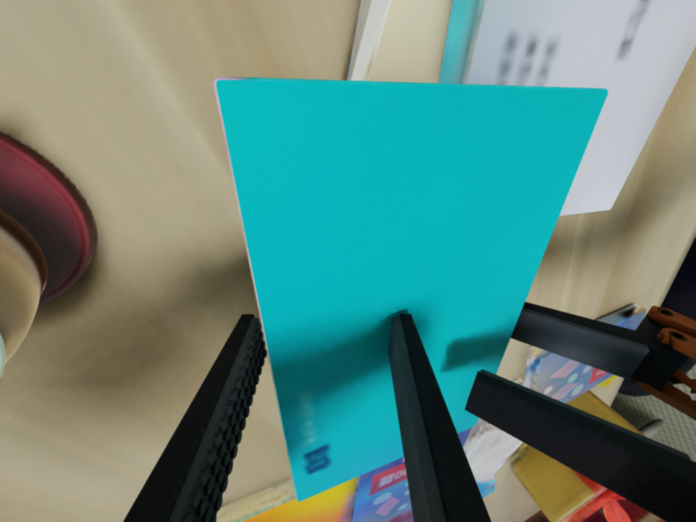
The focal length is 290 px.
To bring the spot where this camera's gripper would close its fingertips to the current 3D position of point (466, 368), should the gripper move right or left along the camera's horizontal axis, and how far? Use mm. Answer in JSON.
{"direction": "right", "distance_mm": 71}

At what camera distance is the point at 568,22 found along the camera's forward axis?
0.12 meters

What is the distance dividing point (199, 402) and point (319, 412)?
61mm

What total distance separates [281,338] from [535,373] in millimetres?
433

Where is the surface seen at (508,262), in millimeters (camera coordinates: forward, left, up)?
(121, -67, 0)

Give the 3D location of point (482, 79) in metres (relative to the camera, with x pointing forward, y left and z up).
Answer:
(0.114, -0.053, 0.072)

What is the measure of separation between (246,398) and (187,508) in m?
0.03

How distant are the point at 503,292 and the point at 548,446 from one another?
0.196 feet

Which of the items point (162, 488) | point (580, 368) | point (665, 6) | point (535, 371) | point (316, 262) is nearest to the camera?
point (162, 488)

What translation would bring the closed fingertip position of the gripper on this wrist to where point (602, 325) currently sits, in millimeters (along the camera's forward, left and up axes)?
(23, -133, -3)

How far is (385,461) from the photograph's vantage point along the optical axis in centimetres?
17.1

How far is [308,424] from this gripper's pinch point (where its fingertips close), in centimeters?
4.6

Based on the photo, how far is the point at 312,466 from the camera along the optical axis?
14.5 centimetres

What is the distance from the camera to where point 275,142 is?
0.07 m

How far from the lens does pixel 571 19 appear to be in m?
0.12

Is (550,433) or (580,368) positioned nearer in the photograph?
(550,433)

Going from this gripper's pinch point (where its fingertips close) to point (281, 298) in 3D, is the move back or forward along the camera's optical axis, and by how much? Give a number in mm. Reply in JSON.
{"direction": "back", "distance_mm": 27}

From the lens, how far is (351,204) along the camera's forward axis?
0.08m

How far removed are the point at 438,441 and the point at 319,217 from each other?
6.5 centimetres

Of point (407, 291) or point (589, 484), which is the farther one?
point (589, 484)

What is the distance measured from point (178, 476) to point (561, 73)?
0.637 ft

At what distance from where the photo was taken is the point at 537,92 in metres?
0.09

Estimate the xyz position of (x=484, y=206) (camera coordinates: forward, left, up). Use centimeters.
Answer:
(10.2, -4.8, 1.9)

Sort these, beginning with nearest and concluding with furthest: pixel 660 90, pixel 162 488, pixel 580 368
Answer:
pixel 162 488 < pixel 660 90 < pixel 580 368

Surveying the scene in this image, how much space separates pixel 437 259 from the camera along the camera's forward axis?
4.18 inches

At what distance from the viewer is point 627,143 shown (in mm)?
163
